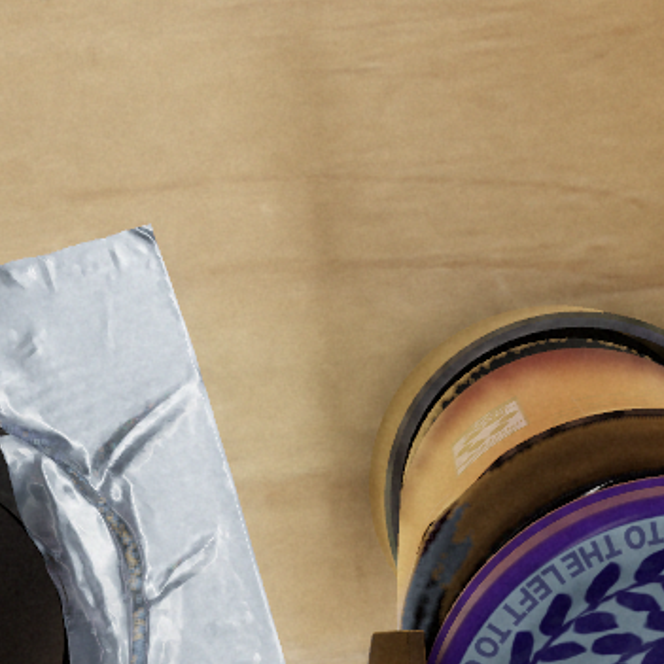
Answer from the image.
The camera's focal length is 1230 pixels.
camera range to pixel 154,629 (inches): 11
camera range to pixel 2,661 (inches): 9
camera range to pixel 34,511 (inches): 11
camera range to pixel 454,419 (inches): 9
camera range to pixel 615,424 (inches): 7
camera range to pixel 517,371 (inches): 9
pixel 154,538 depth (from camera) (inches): 11
